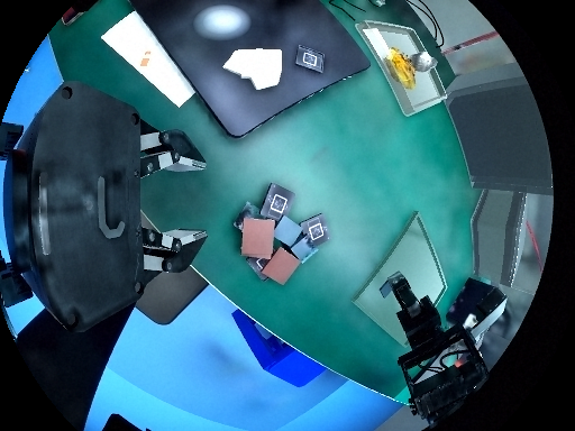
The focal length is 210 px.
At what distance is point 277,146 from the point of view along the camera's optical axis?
24.3 centimetres

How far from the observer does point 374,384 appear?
0.417 meters

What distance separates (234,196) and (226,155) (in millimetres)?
49

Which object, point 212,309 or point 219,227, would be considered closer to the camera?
point 219,227

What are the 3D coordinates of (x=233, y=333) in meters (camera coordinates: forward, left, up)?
(1.085, 0.330, -0.717)

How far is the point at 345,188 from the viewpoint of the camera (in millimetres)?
284

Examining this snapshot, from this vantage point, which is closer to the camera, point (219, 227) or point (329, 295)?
point (219, 227)

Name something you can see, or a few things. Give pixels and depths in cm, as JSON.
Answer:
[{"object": "white paper sheet", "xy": [179, 91], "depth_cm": 19.0}, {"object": "shallow tray", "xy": [408, 40], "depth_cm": 30.5}, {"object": "dark grey container", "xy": [484, 113], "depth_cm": 28.3}, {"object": "black rectangular plate", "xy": [222, 31], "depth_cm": 18.1}]

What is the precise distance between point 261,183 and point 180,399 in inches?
71.91

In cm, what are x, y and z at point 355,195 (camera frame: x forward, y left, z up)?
(29.2, -9.9, 2.9)

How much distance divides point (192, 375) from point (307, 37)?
171.3 centimetres

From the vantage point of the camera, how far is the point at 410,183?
0.334 m

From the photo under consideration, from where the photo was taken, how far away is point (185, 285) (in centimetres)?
75.7

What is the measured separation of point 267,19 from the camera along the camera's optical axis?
0.196m

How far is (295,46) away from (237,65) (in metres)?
0.093

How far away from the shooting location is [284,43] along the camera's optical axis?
21.0cm

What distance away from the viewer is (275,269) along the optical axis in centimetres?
25.1

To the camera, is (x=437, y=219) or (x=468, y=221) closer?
(x=437, y=219)
